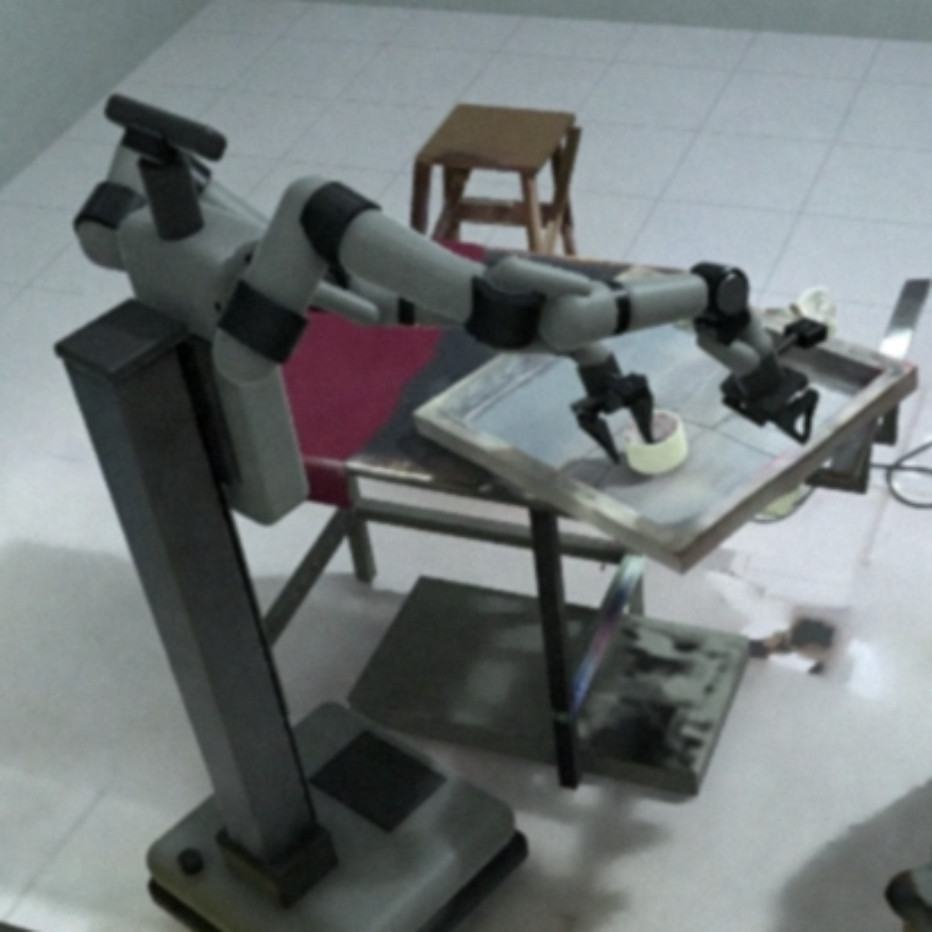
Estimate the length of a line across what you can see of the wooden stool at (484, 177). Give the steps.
Real size ≈ 32.8 cm
Opposite edges: (412, 171), (568, 184)
Apparent size = sqrt((568 - 412)^2 + (184 - 171)^2) = 157 px
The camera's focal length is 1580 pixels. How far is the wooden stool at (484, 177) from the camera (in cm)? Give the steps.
Distance from the camera = focal length * real size / apparent size = 1580 * 32.8 / 157 = 330.1 cm
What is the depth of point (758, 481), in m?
2.124
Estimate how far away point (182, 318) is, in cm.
195.4
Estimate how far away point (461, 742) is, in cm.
305.5
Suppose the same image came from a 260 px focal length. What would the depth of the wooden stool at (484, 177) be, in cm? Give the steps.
Distance from the camera = focal length * real size / apparent size = 260 * 32.8 / 157 = 54.3 cm
